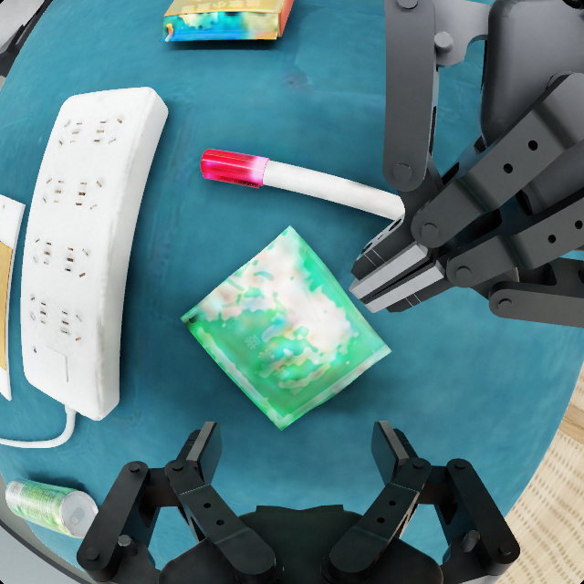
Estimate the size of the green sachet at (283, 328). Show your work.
Actual span ≈ 9.8 cm
Endpoints: (235, 271), (337, 393)
Apparent span = √((337 - 235)² + (393 - 271)²) = 159 px
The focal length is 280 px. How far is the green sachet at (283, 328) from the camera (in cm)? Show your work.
Depth = focal length · actual span / apparent span = 280 · 9.8 / 159 = 17.3 cm
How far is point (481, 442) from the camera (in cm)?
17.7
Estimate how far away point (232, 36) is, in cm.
13.2
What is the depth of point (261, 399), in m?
0.170
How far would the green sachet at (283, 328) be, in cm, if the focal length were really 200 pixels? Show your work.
Depth = focal length · actual span / apparent span = 200 · 9.8 / 159 = 12.3 cm
